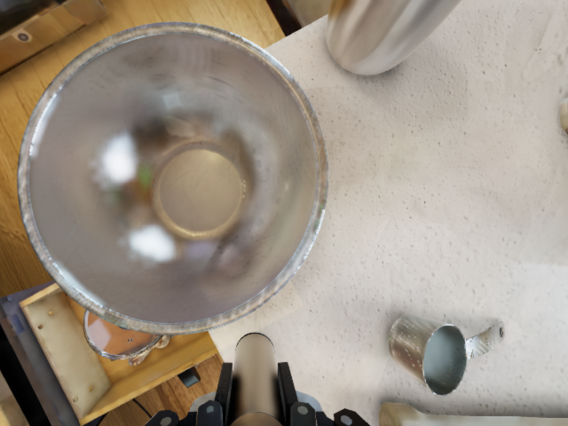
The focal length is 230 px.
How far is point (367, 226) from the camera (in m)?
0.220
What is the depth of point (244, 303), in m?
0.144
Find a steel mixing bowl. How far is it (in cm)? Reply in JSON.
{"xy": [199, 218], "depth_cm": 22.1}
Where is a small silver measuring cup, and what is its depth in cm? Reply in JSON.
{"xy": [422, 337], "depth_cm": 17.7}
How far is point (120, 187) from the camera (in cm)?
20.7
